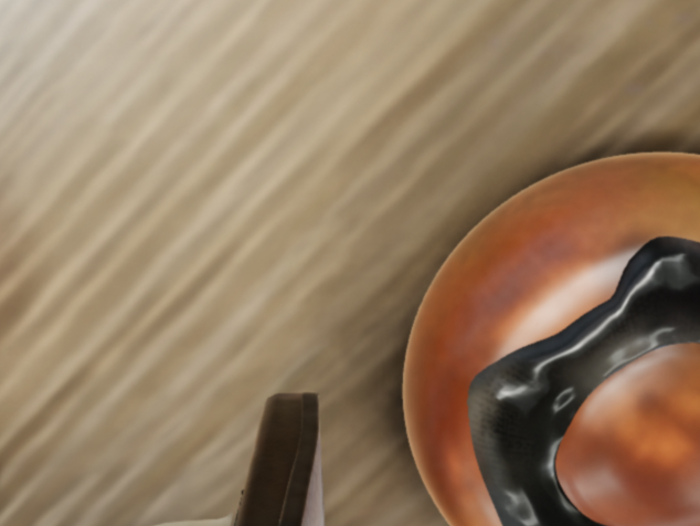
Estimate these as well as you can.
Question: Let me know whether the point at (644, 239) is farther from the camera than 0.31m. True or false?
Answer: false

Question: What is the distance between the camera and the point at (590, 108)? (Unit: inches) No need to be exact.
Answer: 7in

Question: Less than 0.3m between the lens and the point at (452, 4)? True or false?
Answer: true

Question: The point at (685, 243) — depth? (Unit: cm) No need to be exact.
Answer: 15cm

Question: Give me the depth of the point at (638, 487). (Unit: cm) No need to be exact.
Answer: 15cm

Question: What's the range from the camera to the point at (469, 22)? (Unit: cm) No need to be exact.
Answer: 17cm

